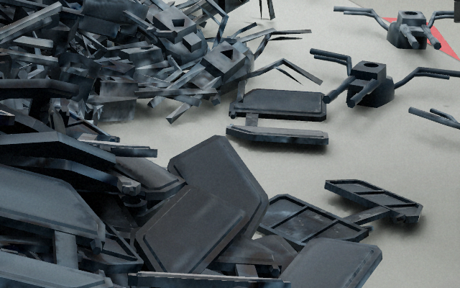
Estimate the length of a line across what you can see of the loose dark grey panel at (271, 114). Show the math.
Physical size: about 4.4 cm
Opposite edges: (228, 112), (326, 118)
Size in pixels = sqrt((326 - 228)^2 + (118 - 112)^2) = 98 px
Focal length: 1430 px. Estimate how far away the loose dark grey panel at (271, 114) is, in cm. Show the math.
Distance from the camera = focal length * physical size / size in pixels = 1430 * 4.4 / 98 = 64.2 cm
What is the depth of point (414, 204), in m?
0.539
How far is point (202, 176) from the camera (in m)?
0.471
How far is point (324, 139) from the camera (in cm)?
59.3
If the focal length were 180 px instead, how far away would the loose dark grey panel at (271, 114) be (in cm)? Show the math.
Distance from the camera = focal length * physical size / size in pixels = 180 * 4.4 / 98 = 8.1 cm
